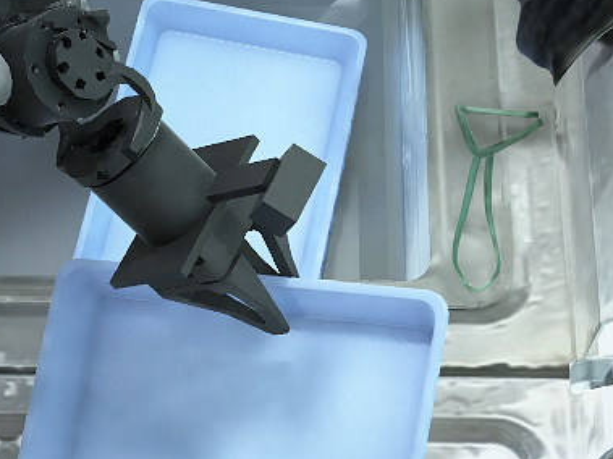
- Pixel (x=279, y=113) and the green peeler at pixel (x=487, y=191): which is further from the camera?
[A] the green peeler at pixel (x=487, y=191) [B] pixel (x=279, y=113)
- [B] pixel (x=279, y=113)
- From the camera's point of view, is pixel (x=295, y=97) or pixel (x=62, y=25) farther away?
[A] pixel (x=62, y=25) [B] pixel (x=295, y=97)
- [B] pixel (x=295, y=97)
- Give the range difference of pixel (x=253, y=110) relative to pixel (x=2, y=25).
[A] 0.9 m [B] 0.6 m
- [B] 0.6 m
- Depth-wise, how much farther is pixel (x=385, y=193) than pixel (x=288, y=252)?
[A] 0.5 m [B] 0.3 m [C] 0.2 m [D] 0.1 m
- [A] 0.5 m
